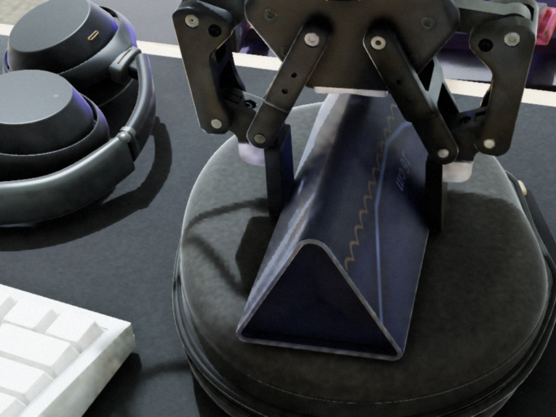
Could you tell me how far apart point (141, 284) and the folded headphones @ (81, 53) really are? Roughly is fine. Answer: 18 cm
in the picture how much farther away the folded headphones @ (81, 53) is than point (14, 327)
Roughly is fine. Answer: 17 cm
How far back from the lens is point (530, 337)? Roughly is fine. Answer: 42 cm
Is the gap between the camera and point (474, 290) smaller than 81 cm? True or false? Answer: True
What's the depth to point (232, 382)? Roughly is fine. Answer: 43 cm
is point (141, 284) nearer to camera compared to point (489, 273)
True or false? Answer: False
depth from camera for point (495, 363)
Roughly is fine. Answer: 41 cm
